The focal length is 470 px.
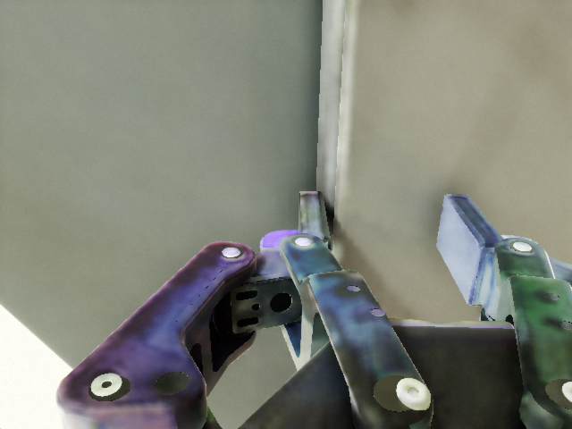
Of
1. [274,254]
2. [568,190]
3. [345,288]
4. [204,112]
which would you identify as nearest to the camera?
[345,288]

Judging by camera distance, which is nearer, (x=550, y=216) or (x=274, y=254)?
(x=274, y=254)

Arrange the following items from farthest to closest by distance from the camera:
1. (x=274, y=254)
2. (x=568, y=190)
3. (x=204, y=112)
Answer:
(x=568, y=190), (x=204, y=112), (x=274, y=254)

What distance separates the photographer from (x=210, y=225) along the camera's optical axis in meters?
0.168

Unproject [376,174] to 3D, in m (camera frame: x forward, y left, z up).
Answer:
(0.155, -0.030, 0.013)

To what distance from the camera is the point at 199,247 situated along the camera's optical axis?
0.170 metres

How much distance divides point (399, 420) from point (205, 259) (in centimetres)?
6.2

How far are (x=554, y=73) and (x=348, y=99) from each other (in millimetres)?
78

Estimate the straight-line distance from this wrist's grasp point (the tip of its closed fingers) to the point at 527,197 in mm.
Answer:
61

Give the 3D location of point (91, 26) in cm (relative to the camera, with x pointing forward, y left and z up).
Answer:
(13.2, 5.4, 5.3)

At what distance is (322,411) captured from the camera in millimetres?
76

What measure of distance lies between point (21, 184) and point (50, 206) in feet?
0.033

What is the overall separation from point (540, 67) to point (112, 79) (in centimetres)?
13.9

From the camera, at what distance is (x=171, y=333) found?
0.291 feet

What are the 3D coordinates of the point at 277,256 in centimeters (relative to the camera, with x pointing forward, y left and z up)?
(12.7, 0.2, -1.1)

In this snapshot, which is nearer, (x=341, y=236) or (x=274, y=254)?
(x=274, y=254)

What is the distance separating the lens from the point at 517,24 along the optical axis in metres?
0.151

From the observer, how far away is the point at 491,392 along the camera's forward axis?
0.266ft

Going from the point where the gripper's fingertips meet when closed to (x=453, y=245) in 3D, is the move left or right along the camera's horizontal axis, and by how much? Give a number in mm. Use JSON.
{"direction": "right", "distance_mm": 20}

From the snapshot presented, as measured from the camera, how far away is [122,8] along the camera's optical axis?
5.24 inches

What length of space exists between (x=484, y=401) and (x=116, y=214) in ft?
0.397

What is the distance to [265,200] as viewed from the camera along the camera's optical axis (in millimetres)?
171

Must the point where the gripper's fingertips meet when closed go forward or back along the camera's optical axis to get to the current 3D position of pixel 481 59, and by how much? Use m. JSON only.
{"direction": "back", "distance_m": 0.019}

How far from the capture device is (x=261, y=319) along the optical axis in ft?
0.396

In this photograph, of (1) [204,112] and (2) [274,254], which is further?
(1) [204,112]

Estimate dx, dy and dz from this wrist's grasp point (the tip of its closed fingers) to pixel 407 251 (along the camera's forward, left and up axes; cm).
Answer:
(0.2, -1.1, -1.3)
